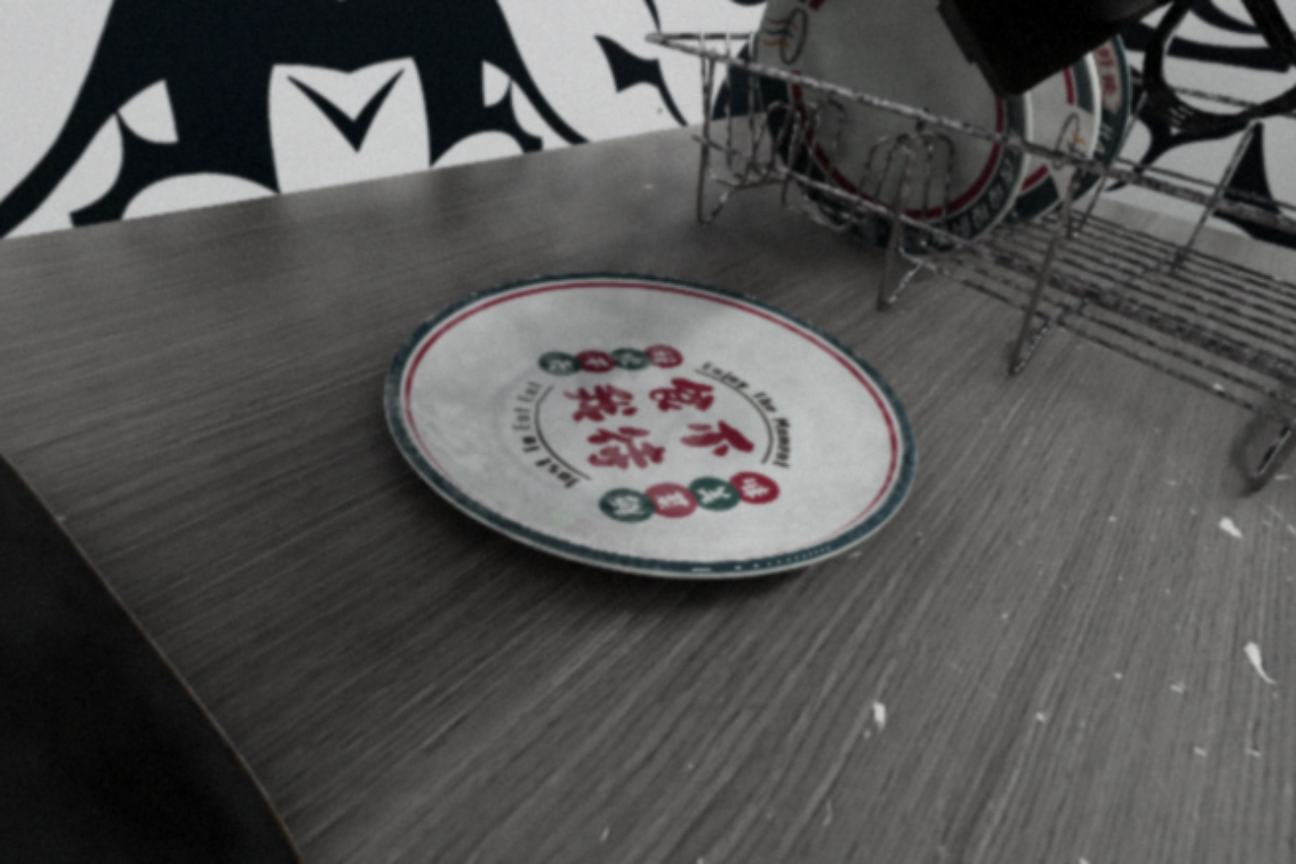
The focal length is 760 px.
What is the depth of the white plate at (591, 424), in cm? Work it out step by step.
True span ≈ 19.4 cm
Edge pixels: (388, 372), (913, 477)
Span in the image = √((913 - 388)² + (477 - 372)²) = 535 px
Depth = focal length × true span / span in the image = 760 × 19.4 / 535 = 27.6 cm
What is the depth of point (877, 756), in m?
0.199
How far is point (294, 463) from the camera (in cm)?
26.7
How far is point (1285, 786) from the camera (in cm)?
20.6
